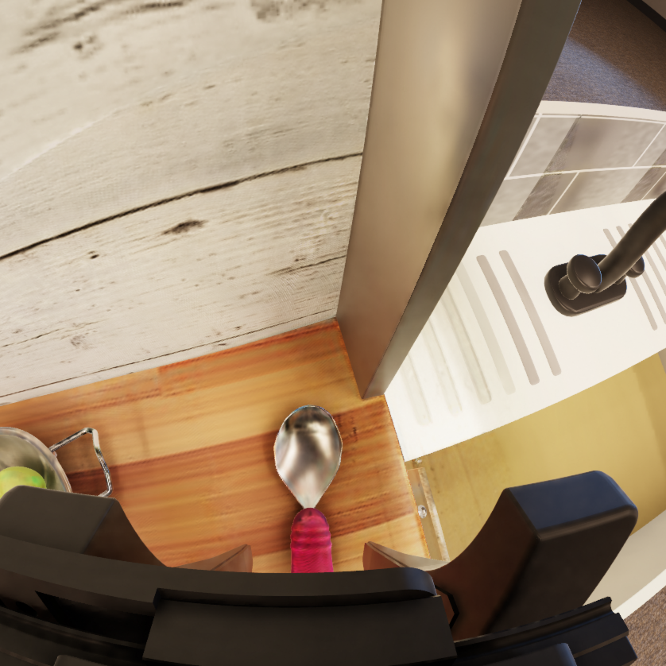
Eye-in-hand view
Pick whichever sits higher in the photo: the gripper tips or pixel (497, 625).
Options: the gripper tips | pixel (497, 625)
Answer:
the gripper tips
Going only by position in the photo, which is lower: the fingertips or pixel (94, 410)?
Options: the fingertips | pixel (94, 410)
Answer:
the fingertips
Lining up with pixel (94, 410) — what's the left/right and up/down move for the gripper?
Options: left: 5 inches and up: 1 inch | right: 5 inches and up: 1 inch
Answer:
left: 5 inches and up: 1 inch
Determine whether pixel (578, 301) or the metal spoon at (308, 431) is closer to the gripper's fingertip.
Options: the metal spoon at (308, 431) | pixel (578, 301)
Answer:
the metal spoon at (308, 431)
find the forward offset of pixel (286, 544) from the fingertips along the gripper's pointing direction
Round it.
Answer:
1 inch
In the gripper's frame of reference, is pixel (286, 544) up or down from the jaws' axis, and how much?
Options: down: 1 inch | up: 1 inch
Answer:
down: 1 inch
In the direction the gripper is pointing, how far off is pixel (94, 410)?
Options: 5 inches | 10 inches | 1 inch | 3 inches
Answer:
3 inches
